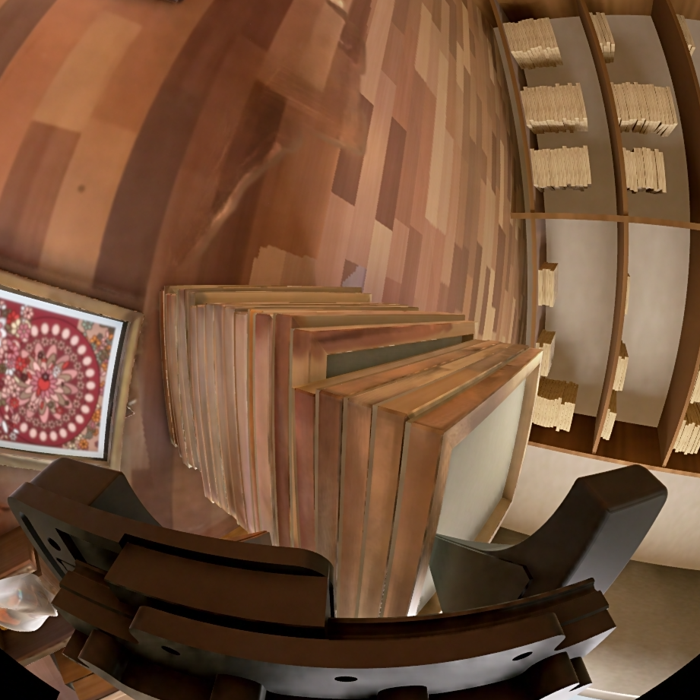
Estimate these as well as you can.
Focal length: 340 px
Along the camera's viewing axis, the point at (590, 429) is 147.1 cm out.
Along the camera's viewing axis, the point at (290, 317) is 15.2 cm out.
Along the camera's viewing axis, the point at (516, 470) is 28.0 cm out.
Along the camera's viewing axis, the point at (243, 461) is 20.0 cm out.
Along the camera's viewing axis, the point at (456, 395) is 13.5 cm out.
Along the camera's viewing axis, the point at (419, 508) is 10.6 cm out.
